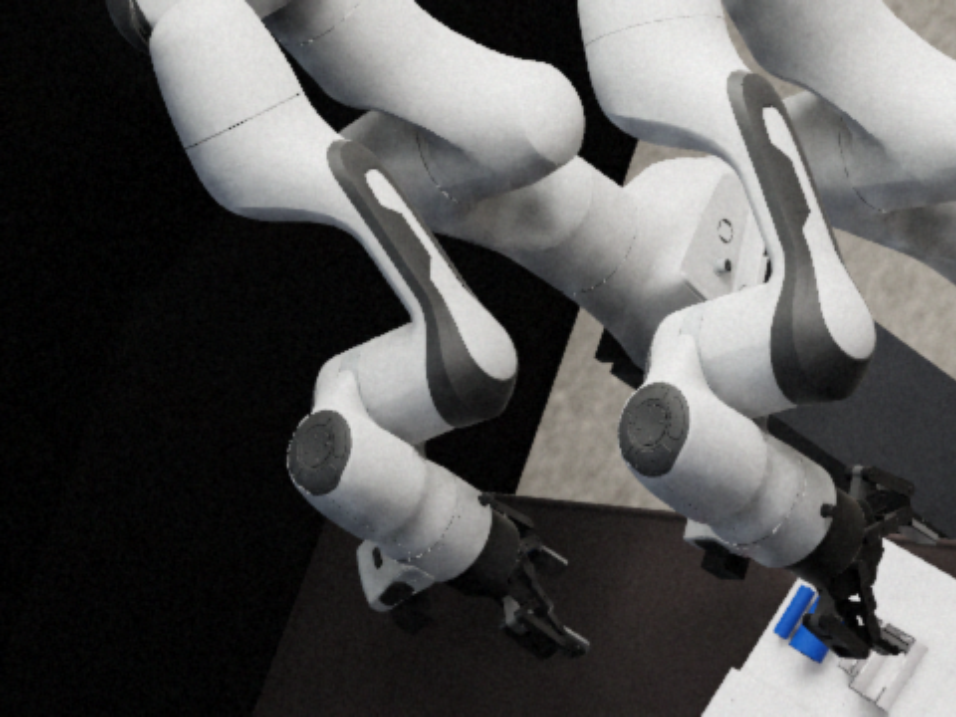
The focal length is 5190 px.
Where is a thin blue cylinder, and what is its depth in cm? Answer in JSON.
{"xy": [803, 592], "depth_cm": 456.5}
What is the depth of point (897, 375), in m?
4.97
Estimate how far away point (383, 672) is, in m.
4.89
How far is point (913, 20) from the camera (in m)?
5.97
